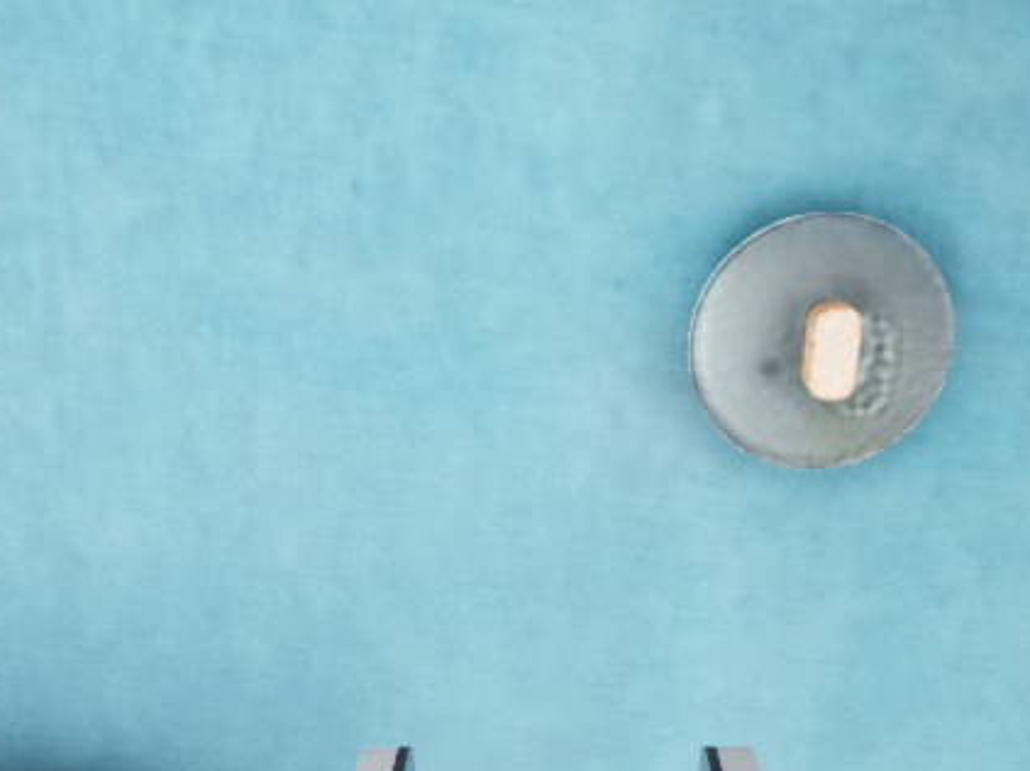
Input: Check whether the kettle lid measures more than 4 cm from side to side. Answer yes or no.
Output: Yes
